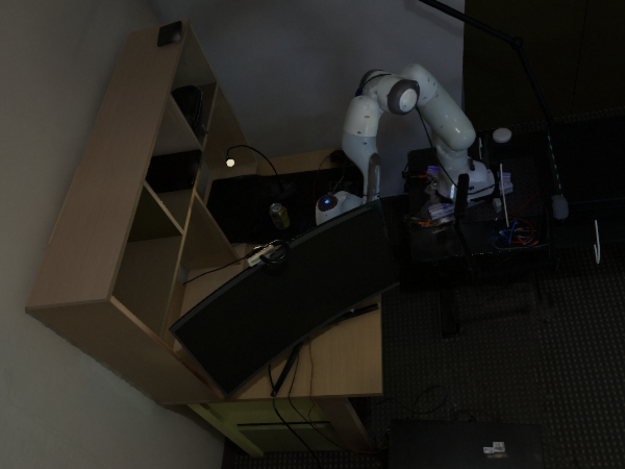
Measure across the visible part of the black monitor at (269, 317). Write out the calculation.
Real size ≈ 73.0 cm
Endpoints: (205, 372), (384, 221)
Size in pixels = √((384 - 205)² + (372 - 221)²) = 234 px
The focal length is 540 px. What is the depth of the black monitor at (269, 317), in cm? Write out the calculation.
Distance from the camera = focal length × real size / size in pixels = 540 × 73.0 / 234 = 168.5 cm
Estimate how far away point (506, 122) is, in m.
3.301
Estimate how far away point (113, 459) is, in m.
1.789
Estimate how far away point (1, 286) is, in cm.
142.1
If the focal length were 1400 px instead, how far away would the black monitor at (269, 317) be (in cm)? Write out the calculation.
Distance from the camera = focal length × real size / size in pixels = 1400 × 73.0 / 234 = 436.8 cm
